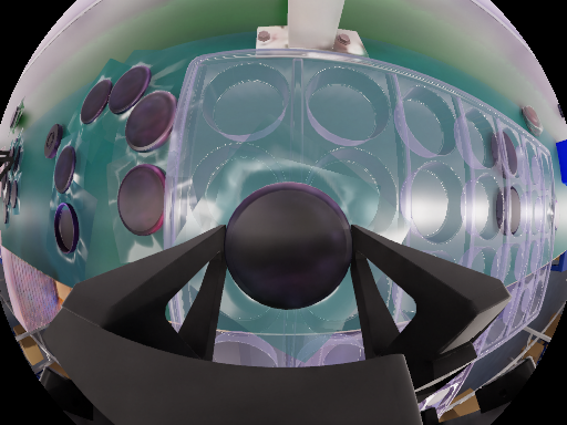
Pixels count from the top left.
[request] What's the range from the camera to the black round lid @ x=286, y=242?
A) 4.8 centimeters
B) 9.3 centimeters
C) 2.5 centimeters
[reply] B
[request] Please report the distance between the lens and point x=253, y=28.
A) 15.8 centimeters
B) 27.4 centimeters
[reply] A
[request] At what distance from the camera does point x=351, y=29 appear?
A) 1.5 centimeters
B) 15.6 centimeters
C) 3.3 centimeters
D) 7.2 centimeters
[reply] B
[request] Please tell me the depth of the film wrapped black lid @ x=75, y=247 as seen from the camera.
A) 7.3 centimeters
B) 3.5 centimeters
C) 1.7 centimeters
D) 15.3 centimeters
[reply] D
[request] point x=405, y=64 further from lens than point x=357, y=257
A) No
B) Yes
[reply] B
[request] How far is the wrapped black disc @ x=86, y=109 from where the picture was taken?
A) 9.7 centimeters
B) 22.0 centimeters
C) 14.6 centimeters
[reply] C
